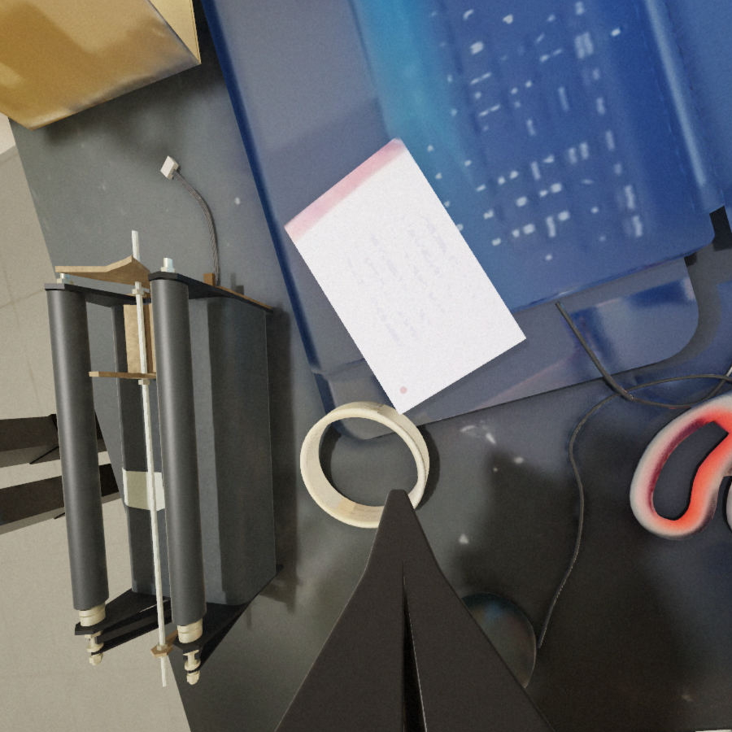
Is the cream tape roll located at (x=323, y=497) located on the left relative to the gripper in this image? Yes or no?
yes
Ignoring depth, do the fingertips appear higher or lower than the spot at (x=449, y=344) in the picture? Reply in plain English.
In the picture, the fingertips appear lower than the spot at (x=449, y=344).
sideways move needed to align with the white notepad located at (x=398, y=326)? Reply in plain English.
Relative to the jaws, the side-to-side position of the white notepad located at (x=398, y=326) is 0.5 centimeters right.
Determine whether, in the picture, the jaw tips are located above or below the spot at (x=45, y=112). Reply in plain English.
In the picture, the jaw tips are below the spot at (x=45, y=112).
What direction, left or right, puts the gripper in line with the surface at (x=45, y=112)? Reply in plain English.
To bring the tool in line with the surface at (x=45, y=112), nudge it left.
